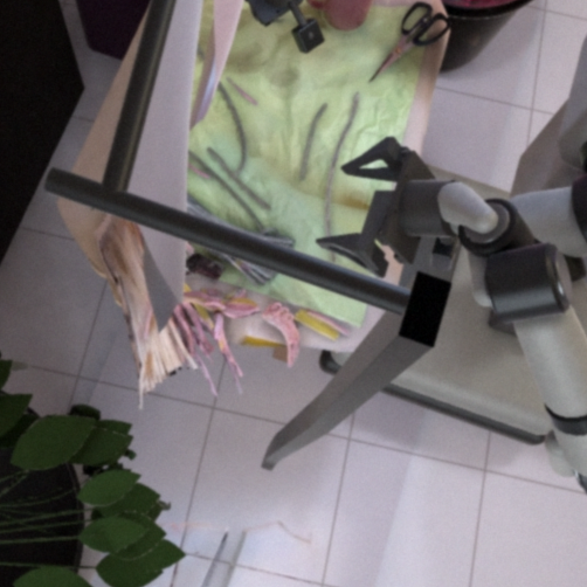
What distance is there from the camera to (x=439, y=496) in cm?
167.8

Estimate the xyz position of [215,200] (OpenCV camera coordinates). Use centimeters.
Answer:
(-12.8, -15.3, 129.7)

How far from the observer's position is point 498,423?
162.0 cm

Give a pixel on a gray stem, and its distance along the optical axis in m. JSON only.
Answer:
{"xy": [214, 175], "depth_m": 1.302}

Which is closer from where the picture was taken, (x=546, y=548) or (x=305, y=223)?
(x=305, y=223)

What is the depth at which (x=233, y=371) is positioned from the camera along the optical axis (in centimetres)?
124.6

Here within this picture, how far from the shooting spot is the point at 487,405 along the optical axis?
60.96 inches

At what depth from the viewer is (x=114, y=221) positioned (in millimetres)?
1225

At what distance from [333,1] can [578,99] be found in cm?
59.1

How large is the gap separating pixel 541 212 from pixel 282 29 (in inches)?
27.68

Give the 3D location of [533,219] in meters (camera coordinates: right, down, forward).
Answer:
(0.267, -0.083, 0.891)

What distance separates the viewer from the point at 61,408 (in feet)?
5.423

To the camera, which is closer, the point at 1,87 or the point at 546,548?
the point at 1,87

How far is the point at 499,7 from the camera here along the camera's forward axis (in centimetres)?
164.2

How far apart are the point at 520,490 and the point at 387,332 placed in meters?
1.285

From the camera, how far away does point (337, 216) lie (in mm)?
1309

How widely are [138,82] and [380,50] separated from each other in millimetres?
963
